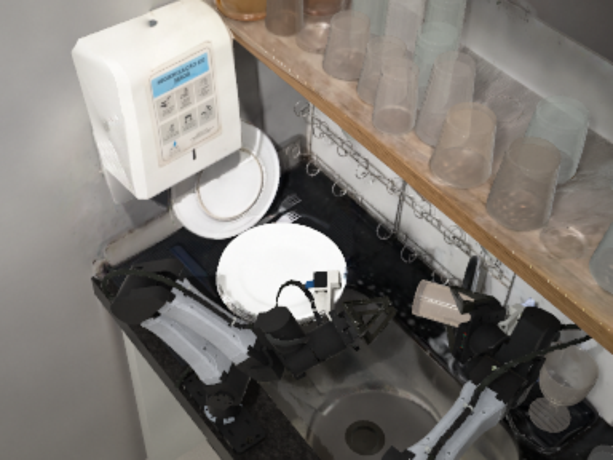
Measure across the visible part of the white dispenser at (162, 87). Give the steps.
Real size ≈ 33.2 cm
Endpoints: (137, 17), (194, 173)
Size in the image = √((194 − 137)² + (173 − 17)²) = 166 px
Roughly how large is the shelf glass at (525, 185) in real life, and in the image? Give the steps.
Real size ≈ 13.4 cm
Endpoints: (511, 228), (541, 139)
Size in the image = √((541 − 511)² + (228 − 139)²) = 94 px
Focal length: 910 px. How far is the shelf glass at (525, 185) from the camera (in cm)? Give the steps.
Distance from the camera = focal length × real size ÷ size in the image = 910 × 13.4 ÷ 94 = 129.7 cm
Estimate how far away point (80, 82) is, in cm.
170.6
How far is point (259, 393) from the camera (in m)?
1.840
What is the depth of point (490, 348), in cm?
137.4
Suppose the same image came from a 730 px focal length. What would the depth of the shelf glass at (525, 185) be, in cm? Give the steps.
Distance from the camera = focal length × real size ÷ size in the image = 730 × 13.4 ÷ 94 = 104.1 cm
